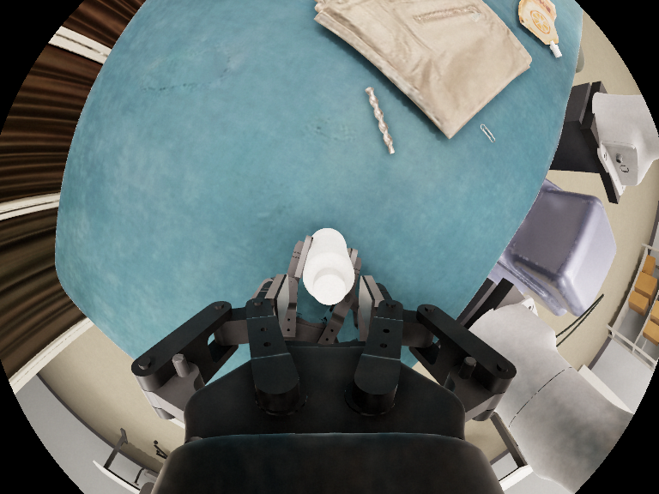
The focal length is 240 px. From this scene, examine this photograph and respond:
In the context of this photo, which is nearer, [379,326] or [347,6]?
[379,326]

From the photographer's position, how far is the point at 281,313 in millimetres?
130

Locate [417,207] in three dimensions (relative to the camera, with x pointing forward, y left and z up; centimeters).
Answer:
(25.9, -10.1, 4.6)

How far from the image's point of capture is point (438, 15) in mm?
169

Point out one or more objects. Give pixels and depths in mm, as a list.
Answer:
- white bottle (334, 254): 163 mm

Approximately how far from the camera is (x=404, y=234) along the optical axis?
0.878 feet

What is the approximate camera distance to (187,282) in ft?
0.917

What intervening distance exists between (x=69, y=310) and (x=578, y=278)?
4.503 feet

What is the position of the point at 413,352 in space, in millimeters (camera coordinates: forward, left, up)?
(107, -42, -53)

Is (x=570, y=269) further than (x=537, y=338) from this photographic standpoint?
Yes

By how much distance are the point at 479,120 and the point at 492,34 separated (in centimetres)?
13.4

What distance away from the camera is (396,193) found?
0.836 ft

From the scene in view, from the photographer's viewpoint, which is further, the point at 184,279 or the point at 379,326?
the point at 184,279

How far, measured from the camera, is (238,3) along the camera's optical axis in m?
0.179

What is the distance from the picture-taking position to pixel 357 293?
0.939 ft

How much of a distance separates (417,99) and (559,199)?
0.413 m

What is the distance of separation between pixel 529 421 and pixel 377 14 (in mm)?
467

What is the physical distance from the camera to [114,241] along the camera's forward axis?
26.1 centimetres
